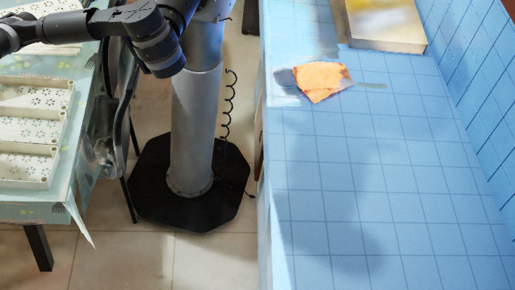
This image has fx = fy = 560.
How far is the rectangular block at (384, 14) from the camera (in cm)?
237.6
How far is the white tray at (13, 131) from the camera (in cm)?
179.2
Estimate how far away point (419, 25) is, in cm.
230.5
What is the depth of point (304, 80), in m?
2.02
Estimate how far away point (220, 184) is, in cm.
255.0
